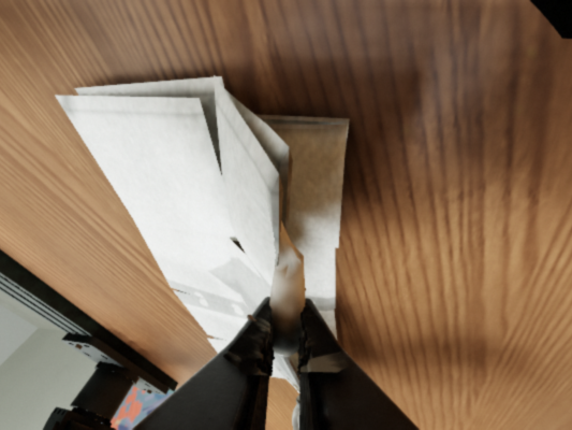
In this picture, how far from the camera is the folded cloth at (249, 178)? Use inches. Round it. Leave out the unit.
3
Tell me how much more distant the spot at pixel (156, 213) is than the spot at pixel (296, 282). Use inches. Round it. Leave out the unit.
3
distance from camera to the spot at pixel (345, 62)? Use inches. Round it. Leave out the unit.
4
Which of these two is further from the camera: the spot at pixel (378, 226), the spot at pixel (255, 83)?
spot at pixel (378, 226)
